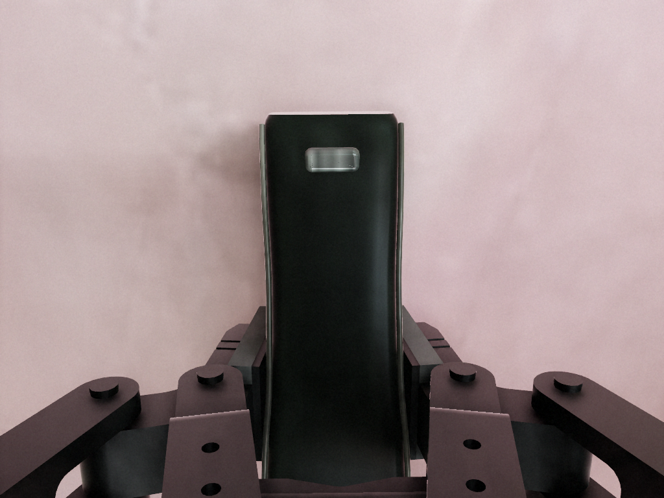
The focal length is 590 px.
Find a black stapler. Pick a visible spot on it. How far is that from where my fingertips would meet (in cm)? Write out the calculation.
Where the fingertips would meet: at (332, 349), depth ≈ 15.2 cm
Black stapler: at (351, 257), depth ≈ 11.8 cm
Ahead = object depth − fingertip depth = 11.8 − 15.2 = -3.4 cm
Right of the fingertips ≈ 0.4 cm
Down from the fingertips ≈ -2.4 cm
Straight-line distance = √(ahead² + right² + down²) = √((-3.4)² + 0.4² + (-2.4)²) = 4.2 cm
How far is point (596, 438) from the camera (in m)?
0.095
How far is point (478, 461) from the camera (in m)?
0.079
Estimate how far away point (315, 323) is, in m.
0.118
